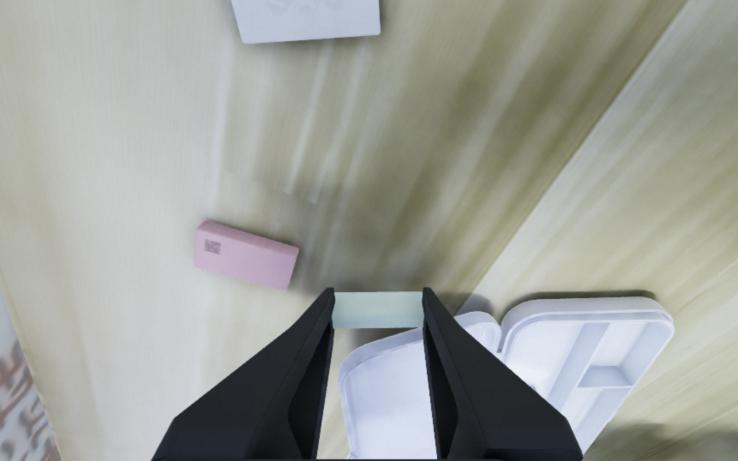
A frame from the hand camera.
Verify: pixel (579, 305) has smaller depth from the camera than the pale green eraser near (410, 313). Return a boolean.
False
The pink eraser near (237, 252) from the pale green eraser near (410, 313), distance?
Approximately 0.084 m.
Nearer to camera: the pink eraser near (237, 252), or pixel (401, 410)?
The pink eraser near (237, 252).
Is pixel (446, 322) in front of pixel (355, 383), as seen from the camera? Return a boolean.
True
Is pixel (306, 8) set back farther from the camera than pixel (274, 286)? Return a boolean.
False
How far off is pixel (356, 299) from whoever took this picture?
Approximately 0.138 m.
